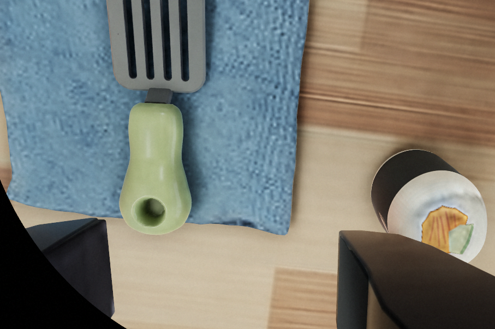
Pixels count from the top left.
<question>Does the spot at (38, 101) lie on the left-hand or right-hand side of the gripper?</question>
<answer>left</answer>
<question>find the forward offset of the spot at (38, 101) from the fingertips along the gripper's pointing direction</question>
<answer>roughly 7.1 cm</answer>
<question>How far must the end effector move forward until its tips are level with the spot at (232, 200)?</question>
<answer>roughly 7.2 cm</answer>
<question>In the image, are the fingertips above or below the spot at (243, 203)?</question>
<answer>below</answer>
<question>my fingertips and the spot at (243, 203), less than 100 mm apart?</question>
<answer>yes</answer>
